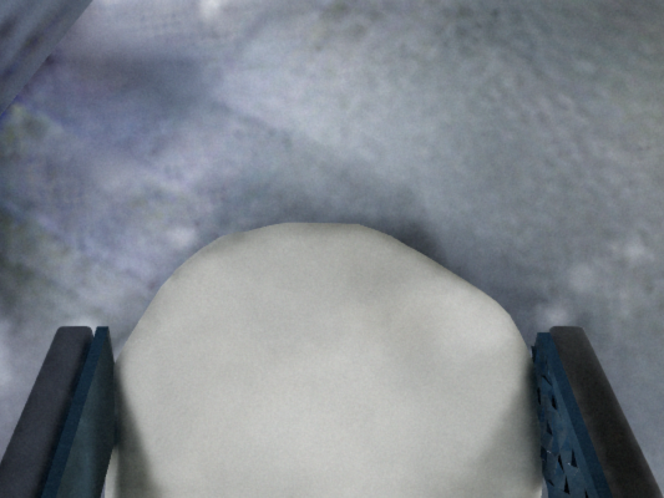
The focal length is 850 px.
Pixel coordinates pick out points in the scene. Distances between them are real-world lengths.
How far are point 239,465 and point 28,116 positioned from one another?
0.095m

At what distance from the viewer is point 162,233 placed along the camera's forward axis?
7.02 inches

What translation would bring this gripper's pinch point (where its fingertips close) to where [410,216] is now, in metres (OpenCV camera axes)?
(0.019, -0.029, 0.028)

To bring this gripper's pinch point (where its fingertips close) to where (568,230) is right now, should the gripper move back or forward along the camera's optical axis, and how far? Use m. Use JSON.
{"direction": "forward", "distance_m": 0.029}

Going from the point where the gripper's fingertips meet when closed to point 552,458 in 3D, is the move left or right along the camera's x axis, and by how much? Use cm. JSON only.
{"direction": "right", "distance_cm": 3.8}

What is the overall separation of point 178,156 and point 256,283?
0.177ft

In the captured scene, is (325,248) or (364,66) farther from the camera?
(364,66)

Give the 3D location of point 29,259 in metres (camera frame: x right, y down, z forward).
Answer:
(-0.064, 0.002, 0.177)

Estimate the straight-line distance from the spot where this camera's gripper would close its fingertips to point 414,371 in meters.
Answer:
0.025

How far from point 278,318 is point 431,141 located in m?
0.066

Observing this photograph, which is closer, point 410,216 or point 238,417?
point 238,417

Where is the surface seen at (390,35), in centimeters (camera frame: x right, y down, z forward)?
(1.3, -4.6, 18.4)

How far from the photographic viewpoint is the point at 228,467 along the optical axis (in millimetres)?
128

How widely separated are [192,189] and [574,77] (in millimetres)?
85

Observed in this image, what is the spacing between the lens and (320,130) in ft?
0.596

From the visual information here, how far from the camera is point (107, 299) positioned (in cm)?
17.7

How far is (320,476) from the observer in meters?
0.128

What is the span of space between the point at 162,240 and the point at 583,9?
104 millimetres

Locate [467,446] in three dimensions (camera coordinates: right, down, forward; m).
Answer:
(0.021, 0.031, 0.134)

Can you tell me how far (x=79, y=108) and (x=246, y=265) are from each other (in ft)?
0.218

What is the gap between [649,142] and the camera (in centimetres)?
18.4

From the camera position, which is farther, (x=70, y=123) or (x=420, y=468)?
(x=70, y=123)

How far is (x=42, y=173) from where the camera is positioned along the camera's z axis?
7.04 inches

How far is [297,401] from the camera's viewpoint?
12.9cm

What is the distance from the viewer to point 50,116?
0.591 ft
